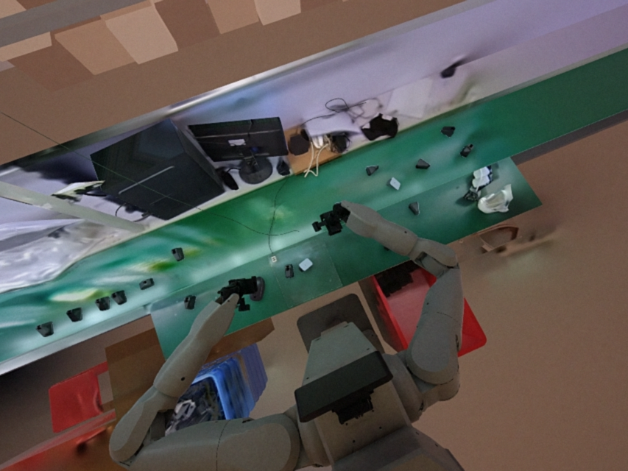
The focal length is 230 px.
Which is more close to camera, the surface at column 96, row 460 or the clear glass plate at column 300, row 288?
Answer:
The clear glass plate at column 300, row 288.
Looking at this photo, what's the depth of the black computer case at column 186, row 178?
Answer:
105.1cm.
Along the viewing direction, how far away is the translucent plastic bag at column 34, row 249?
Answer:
119.7cm.
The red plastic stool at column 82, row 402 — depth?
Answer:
138.9cm.
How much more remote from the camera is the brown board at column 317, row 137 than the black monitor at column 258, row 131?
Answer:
27.2cm.
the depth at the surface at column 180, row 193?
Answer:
111.7cm.
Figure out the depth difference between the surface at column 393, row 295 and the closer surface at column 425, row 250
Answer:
69.3cm.
